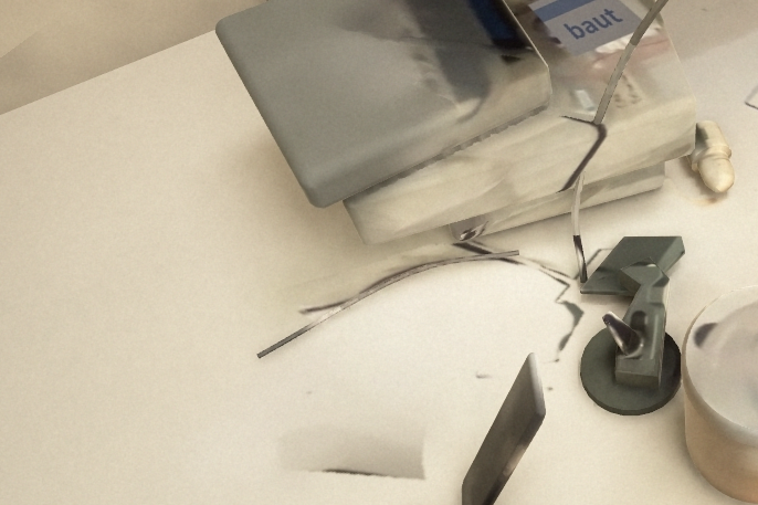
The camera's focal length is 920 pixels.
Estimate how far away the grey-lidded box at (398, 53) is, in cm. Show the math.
Physical size ≈ 18.0 cm
Opposite edges: (263, 118), (505, 2)
Size in the image = √((505 - 263)² + (118 - 2)²) = 268 px
Distance from the camera = focal length × physical size / size in the image = 920 × 18.0 / 268 = 61.8 cm
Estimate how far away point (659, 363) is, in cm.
58.5
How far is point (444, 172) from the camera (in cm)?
59.6
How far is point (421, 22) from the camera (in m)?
0.62
